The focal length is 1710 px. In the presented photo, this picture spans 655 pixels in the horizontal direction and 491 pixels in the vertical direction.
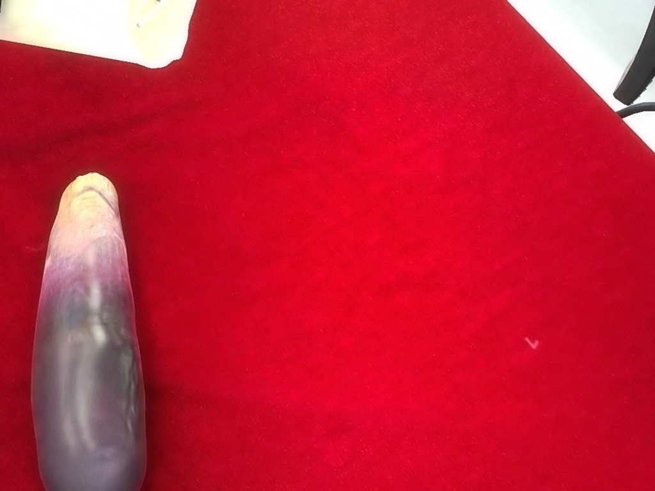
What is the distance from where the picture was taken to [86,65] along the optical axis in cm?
78.7

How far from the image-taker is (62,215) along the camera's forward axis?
713 millimetres

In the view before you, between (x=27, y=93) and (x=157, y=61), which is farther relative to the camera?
(x=27, y=93)

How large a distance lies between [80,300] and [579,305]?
22.1 cm

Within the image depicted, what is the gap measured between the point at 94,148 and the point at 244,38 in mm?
93

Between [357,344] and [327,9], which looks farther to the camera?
[327,9]

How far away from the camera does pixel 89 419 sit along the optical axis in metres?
0.65

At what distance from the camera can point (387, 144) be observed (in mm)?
782

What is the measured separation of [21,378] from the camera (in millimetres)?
707

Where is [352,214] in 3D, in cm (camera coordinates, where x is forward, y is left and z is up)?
(76.2, -1.1, 1.4)

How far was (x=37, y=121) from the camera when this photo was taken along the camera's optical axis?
0.77m

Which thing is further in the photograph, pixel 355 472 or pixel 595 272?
pixel 595 272

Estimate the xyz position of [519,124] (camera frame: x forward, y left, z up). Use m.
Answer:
(0.795, -0.090, 0.056)

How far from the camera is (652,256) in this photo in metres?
0.77

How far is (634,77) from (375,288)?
246mm

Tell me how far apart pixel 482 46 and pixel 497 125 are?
0.04 metres

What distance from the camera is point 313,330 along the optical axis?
2.400ft
